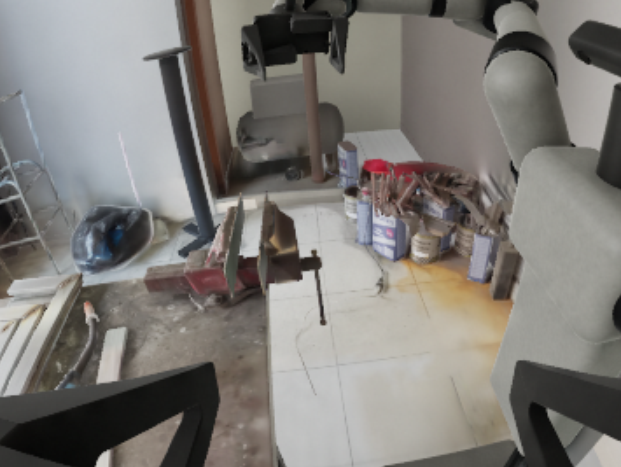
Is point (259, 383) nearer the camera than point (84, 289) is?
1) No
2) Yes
2)
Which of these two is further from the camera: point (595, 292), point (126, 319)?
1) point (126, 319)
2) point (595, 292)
1)
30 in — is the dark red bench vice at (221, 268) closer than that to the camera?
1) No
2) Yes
2)
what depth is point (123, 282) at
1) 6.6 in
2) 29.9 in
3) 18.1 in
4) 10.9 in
2)
